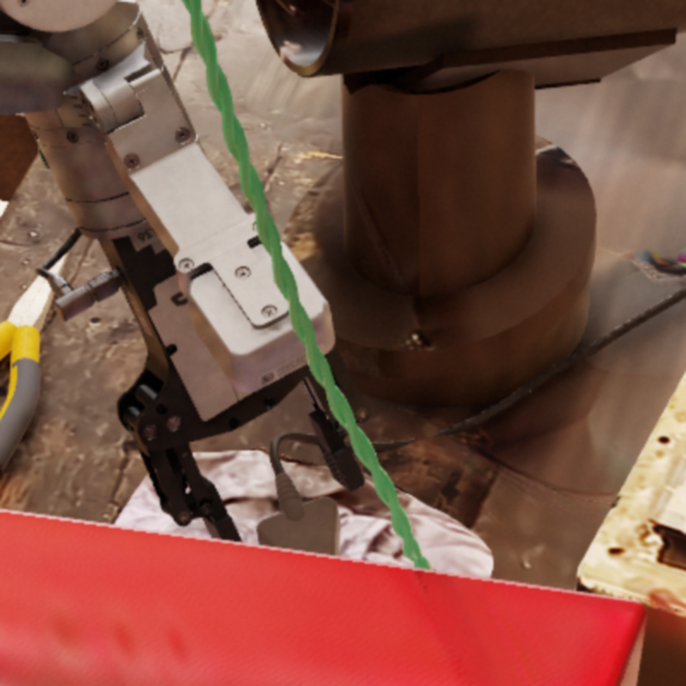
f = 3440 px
[request] Find the distance between the round stand seen at <439, 220> and the camera. Use feet. Digits only.
[reply] 4.9
[request] How far does the camera sit from the spot at pixel <109, 222>? Use feet. Digits only.
[reply] 4.3
[request] Who's closer to the camera, the spot at pixel <315, 626> or the spot at pixel <525, 236>?
[reply] spot at pixel <315, 626>
[request] Camera distance of the spot at pixel <215, 281>? Use feet. Digits only.
[reply] 4.1
[request] Estimate the camera's range to the spot at pixel <416, 251>. Use feet. Digits only.
[reply] 5.0
